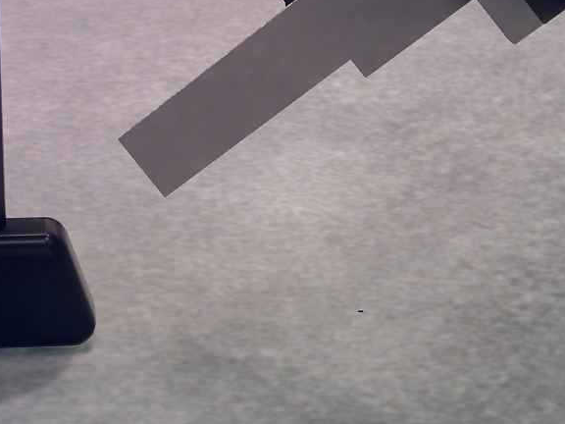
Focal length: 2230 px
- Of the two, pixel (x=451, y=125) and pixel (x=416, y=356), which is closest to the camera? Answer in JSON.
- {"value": "pixel (x=416, y=356)"}
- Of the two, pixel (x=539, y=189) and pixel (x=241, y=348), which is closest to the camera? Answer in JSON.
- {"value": "pixel (x=241, y=348)"}
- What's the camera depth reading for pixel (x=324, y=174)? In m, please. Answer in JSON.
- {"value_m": 1.58}
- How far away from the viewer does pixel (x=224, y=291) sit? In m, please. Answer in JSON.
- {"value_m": 1.40}
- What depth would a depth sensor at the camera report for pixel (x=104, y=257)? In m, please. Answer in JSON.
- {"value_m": 1.44}
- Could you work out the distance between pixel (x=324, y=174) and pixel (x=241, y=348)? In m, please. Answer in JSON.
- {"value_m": 0.28}
